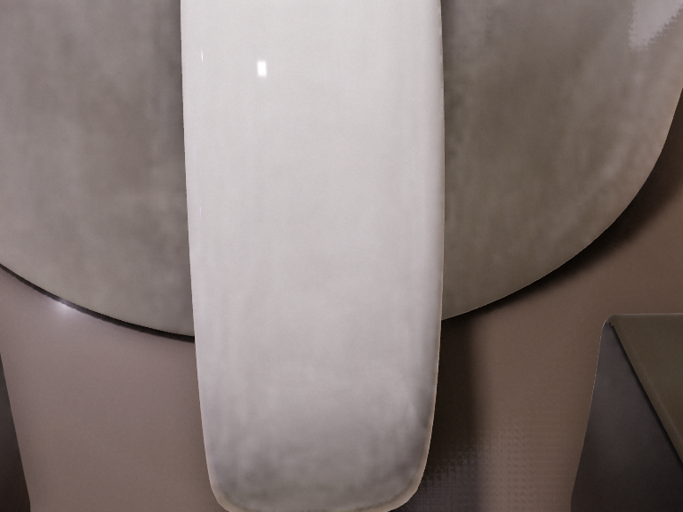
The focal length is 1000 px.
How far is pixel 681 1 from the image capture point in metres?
0.098

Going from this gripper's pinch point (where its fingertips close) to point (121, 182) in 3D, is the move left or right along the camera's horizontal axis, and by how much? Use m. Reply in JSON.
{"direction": "left", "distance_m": 0.018}

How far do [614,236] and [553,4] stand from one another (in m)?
0.046

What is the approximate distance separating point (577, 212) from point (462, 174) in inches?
0.87

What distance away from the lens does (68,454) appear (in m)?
0.102

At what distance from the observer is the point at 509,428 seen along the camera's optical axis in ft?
0.348

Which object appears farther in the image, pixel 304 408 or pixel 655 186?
pixel 655 186

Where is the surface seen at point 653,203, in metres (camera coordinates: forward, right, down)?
(0.126, 0.039, -0.007)

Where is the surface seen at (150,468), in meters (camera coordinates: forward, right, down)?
(0.102, -0.020, 0.022)

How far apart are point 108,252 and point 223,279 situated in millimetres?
48

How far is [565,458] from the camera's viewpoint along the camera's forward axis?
0.104 meters

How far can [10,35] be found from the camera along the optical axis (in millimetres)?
84

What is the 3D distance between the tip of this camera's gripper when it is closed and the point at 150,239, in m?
0.030

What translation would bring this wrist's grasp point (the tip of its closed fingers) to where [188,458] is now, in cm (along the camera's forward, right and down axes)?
(2.6, -1.3, 1.1)

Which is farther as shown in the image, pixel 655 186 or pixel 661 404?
pixel 655 186

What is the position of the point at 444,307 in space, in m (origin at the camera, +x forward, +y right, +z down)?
(0.111, 0.011, 0.006)

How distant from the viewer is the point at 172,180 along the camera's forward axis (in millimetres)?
92

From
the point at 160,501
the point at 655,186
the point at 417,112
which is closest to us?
the point at 417,112

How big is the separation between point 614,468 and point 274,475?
2.3 centimetres

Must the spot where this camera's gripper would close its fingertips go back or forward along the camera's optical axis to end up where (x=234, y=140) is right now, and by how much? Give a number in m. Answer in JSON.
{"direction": "back", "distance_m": 0.022}

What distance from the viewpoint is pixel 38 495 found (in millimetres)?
100

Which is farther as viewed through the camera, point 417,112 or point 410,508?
point 410,508

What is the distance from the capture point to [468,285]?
110 millimetres

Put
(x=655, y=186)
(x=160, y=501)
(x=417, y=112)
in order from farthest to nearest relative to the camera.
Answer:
(x=655, y=186) → (x=160, y=501) → (x=417, y=112)

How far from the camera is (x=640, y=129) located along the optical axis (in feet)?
0.363
